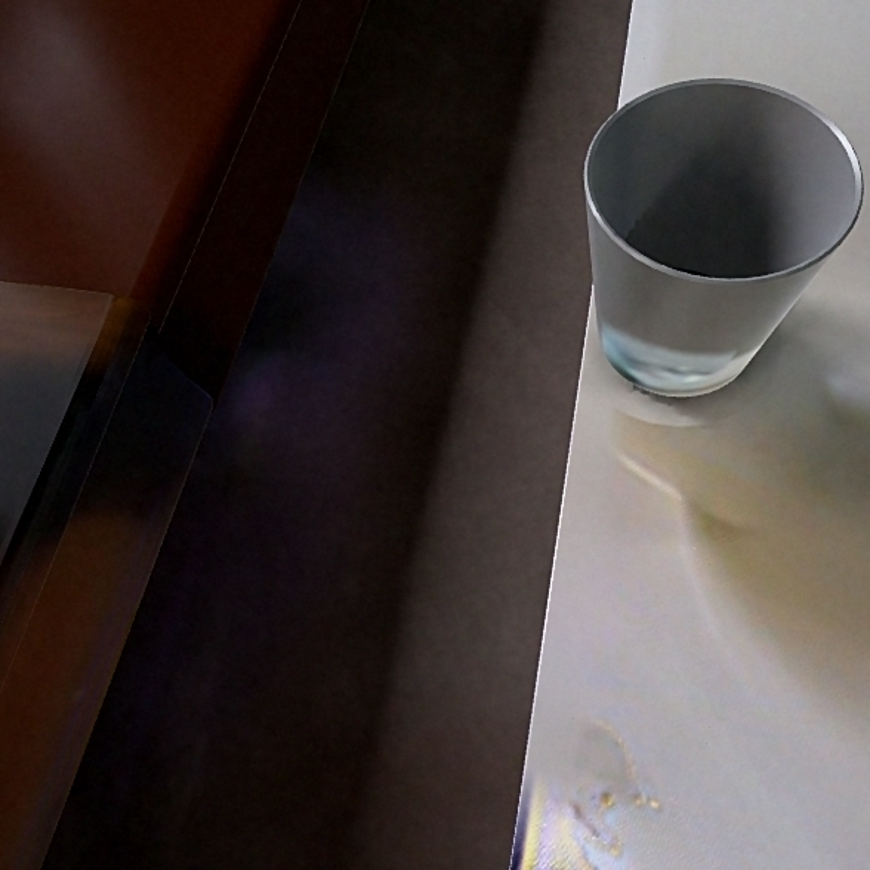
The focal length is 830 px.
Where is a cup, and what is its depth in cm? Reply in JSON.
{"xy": [682, 231], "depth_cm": 36.1}
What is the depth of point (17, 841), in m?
0.534
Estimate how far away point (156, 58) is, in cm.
68.9
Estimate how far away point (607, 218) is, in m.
0.331
